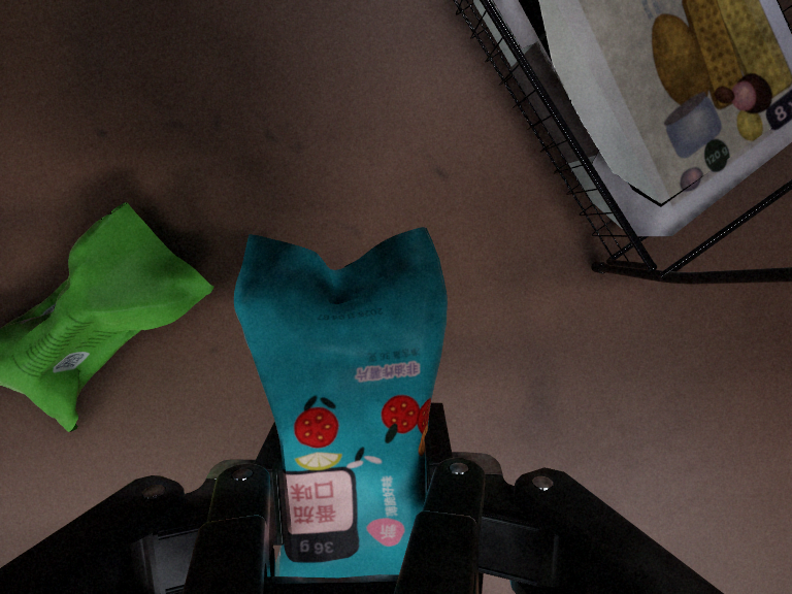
In the wrist view, how should the gripper be shifted to sit in line with the black wire shelf located at (630, 267)?
A. 0.123 m right, then 0.045 m up B. 0.123 m left, then 0.045 m up C. 0.123 m right, then 0.045 m down D. 0.123 m left, then 0.045 m down
A. 0.123 m right, then 0.045 m up

Robot, how far are your fingertips from the green snack bag located at (102, 272)?
A. 0.258 m B. 0.147 m C. 0.455 m D. 0.801 m
B. 0.147 m

Compute the depth of the black wire shelf located at (630, 267) in camera coordinates.
A. 0.135 m B. 0.397 m C. 0.232 m
C. 0.232 m

